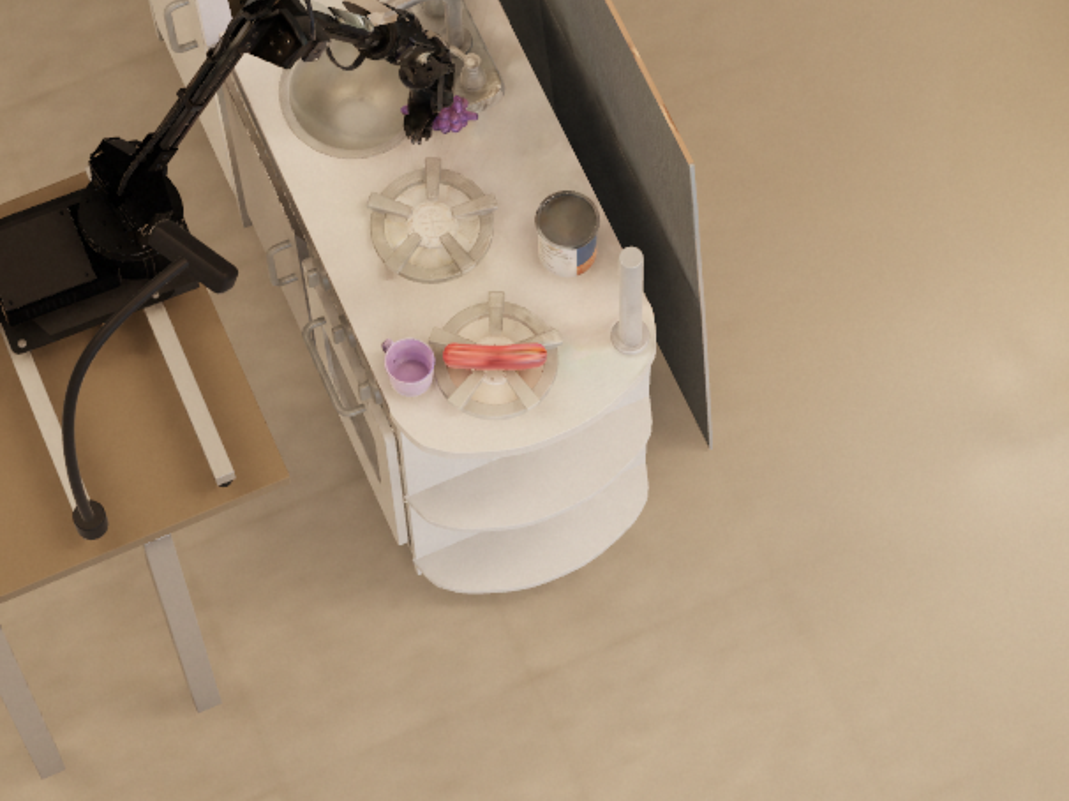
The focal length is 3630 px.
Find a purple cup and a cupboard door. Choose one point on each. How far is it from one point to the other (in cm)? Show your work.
Purple cup: pixel (408, 366), depth ≈ 378.1 cm
Cupboard door: pixel (247, 145), depth ≈ 400.8 cm
Difference across the image ≈ 30.8 cm
Depth difference = 400.8 − 378.1 = 22.7 cm
Straight-line distance = √(difference across the image² + depth difference²) = √(30.8² + 22.7²) = 38.3 cm
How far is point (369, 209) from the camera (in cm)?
385.3
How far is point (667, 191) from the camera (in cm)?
375.1
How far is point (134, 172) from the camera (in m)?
3.53
